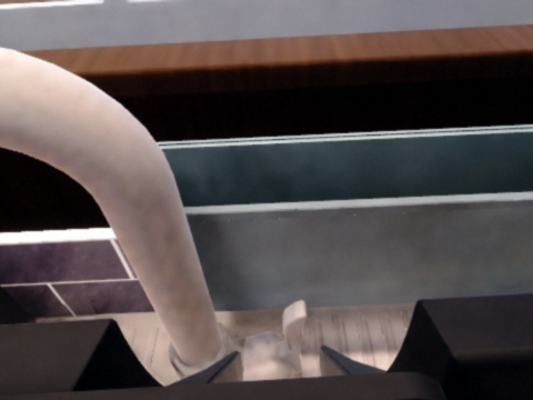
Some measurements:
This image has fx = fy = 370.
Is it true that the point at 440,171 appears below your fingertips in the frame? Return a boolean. False
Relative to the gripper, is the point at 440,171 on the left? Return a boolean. False
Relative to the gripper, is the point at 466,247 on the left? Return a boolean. False
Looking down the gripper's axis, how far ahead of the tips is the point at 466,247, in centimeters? 5.2 cm
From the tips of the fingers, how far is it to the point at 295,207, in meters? 0.062 m
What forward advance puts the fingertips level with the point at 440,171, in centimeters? 8.0 cm
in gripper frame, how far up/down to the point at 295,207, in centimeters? 5.2 cm up
